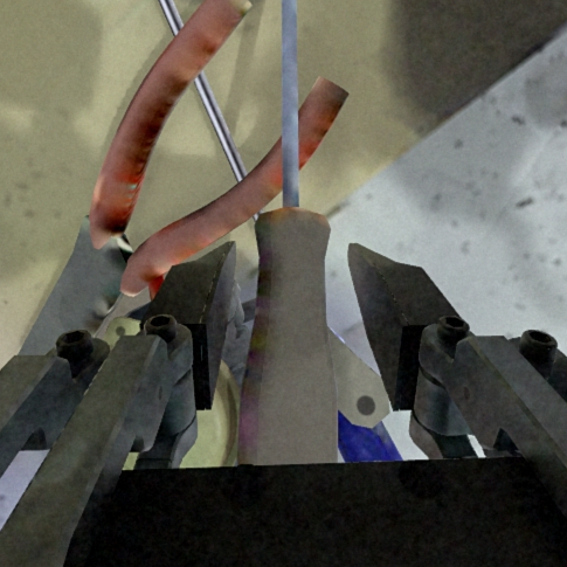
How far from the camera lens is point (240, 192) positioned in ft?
0.53

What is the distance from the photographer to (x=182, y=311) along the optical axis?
0.08 meters

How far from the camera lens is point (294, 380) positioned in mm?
116

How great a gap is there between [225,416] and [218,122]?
0.366 feet

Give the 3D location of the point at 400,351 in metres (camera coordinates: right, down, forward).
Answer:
(0.023, 0.012, 0.084)

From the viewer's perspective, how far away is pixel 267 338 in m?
0.12

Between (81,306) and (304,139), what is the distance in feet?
0.40

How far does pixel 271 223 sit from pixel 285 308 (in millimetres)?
25

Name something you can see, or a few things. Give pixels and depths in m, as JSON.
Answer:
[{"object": "red handled pliers", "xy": [129, 153], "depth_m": 0.160}, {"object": "brown handled screwdriver", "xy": [285, 236], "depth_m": 0.121}]

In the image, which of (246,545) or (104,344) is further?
(104,344)

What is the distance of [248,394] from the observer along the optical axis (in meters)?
0.12

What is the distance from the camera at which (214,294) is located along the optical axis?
3.55 inches

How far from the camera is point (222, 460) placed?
13.0 cm

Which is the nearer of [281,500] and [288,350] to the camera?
[281,500]

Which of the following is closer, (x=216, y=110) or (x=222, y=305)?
(x=222, y=305)

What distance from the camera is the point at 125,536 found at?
0.04 metres

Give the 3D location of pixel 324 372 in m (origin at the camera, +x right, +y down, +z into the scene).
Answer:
(0.011, 0.024, 0.121)

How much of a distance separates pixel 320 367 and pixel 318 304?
0.057ft
